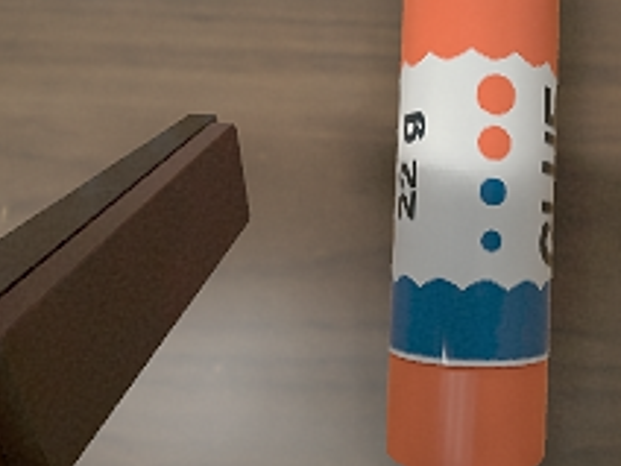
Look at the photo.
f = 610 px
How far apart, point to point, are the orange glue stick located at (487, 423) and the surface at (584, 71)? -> Best guess: 7 cm.
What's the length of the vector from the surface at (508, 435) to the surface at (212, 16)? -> roughly 10 cm
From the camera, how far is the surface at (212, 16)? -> About 13 cm.
